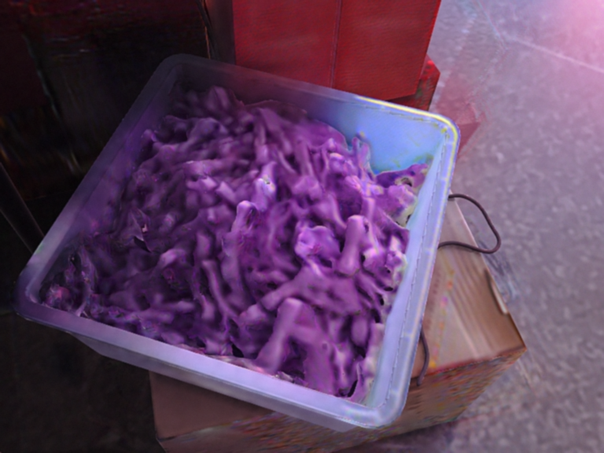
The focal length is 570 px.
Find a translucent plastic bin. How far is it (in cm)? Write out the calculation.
Pixel: (94, 203)
Edge pixels: (71, 196), (430, 282)
Span in the image = √((430 - 71)² + (282 - 196)²) = 369 px
Actual span ≈ 29.5 cm
Distance = focal length × actual span / span in the image = 570 × 29.5 / 369 = 45.6 cm
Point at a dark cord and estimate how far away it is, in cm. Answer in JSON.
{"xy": [455, 242], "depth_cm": 61.5}
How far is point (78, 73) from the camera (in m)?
0.737
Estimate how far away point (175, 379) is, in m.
0.524
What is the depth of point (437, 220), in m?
0.463
